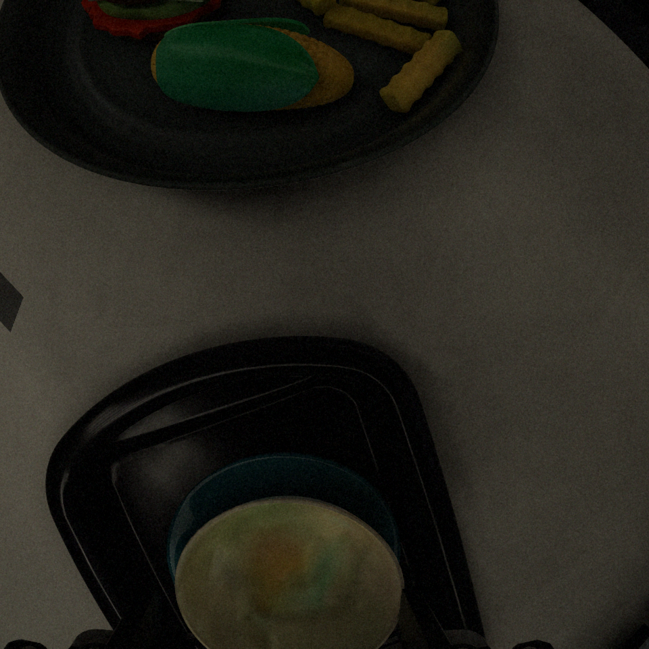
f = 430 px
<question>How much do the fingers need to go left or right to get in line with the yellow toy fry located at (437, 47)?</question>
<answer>7.0cm right, more or less.</answer>
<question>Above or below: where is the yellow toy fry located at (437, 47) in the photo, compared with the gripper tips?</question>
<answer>In the photo, the yellow toy fry located at (437, 47) is above the gripper tips.</answer>
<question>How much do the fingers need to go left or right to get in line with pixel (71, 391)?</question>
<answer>9.4cm left, more or less.</answer>
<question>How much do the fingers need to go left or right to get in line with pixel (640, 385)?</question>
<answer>19.7cm right, more or less.</answer>
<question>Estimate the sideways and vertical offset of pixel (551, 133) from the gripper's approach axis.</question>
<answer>Go 14.4cm right and 20.6cm up.</answer>
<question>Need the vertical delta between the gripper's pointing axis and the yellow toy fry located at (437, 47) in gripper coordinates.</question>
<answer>Around 22.7cm up, I think.</answer>
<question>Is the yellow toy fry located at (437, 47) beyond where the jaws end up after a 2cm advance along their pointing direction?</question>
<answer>no</answer>
